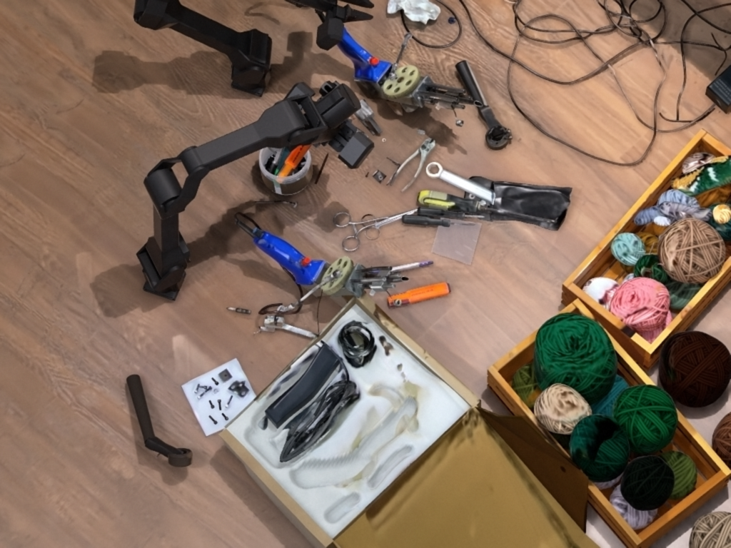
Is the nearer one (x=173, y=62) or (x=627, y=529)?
(x=627, y=529)

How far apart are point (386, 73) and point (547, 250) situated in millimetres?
478

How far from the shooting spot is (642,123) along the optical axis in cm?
453.7

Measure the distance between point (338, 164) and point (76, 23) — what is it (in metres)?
0.623

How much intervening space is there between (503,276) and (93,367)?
80.1cm

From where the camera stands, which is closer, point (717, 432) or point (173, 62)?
point (717, 432)

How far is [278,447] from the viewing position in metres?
4.253

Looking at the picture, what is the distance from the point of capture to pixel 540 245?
445.7cm

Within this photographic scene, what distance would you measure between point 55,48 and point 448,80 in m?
0.796

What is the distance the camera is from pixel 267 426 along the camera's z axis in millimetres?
4276

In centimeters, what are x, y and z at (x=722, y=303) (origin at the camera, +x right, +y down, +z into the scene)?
(67.7, 5.6, 439.4)

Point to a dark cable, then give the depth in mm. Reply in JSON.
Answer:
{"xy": [603, 28], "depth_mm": 4620}

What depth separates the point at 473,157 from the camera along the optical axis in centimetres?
453.3

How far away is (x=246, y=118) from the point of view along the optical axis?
4.589m

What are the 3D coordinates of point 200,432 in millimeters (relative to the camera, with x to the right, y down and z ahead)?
(-309, 298, 4348)

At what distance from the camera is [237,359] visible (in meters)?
4.396

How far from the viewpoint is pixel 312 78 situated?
4615 mm
